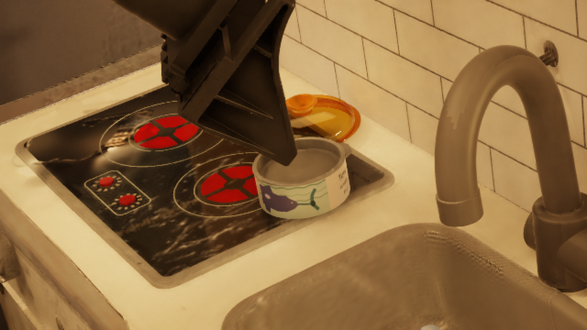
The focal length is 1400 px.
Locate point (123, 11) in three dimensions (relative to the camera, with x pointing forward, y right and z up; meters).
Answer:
(1.376, -0.167, 0.151)

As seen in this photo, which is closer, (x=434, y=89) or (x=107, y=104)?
(x=434, y=89)

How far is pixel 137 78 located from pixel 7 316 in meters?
0.239

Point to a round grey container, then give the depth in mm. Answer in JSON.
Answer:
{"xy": [320, 172], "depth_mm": 975}

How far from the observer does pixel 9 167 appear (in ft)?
3.647

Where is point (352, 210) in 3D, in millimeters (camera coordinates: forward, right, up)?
(972, 41, -32)

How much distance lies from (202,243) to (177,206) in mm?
58

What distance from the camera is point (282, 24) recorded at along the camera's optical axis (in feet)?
2.732

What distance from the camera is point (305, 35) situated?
3.697ft

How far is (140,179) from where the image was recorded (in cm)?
105.1

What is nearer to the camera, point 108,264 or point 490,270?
point 490,270

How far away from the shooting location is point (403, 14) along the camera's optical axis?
97.9 centimetres

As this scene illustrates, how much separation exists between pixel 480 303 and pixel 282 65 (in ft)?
1.165

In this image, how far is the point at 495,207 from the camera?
94.6cm

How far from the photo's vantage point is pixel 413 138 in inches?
40.79

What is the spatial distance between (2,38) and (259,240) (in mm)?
480

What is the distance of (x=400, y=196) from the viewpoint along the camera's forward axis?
978mm

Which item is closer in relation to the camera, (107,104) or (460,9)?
(460,9)
